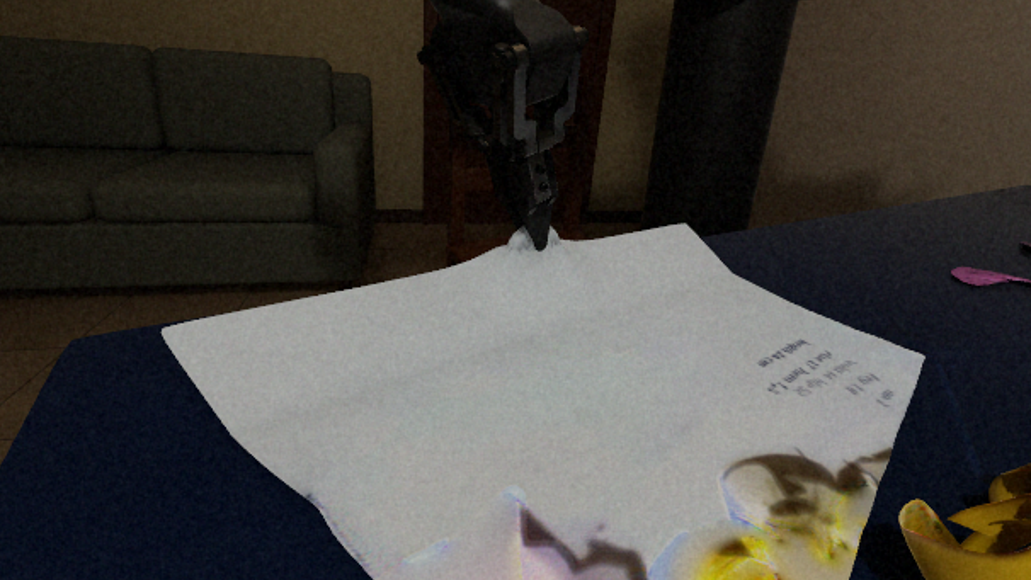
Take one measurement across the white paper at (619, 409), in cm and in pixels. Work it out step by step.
Actual size ≈ 29.4 cm
Edges: (214, 409), (906, 409)
Apparent size = 906 − 214 = 692 px
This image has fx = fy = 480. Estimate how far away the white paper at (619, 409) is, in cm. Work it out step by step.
Depth = focal length × actual size / apparent size = 480 × 29.4 / 692 = 20.4 cm
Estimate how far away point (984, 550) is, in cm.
14.4
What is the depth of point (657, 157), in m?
0.58
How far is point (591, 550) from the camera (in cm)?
14.4
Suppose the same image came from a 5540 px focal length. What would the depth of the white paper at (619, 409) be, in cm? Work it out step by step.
Depth = focal length × actual size / apparent size = 5540 × 29.4 / 692 = 235.4 cm
